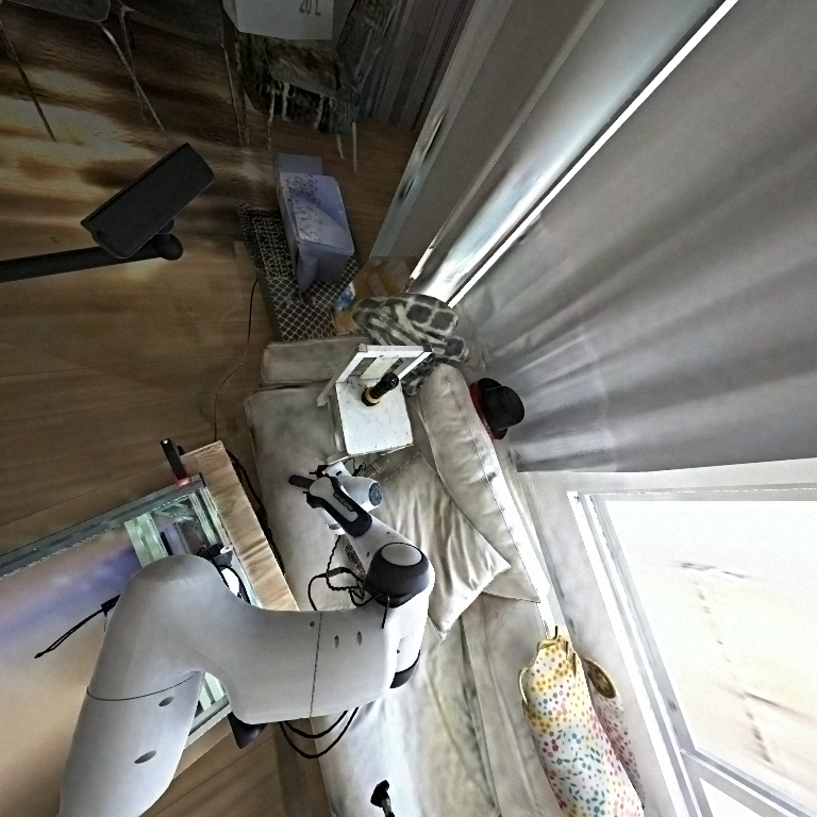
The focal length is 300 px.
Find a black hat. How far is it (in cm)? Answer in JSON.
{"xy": [501, 410], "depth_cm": 113.0}
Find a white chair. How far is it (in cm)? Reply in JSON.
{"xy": [370, 432], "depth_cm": 105.6}
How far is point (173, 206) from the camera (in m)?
0.37
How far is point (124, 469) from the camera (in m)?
1.26
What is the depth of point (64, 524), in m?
0.63
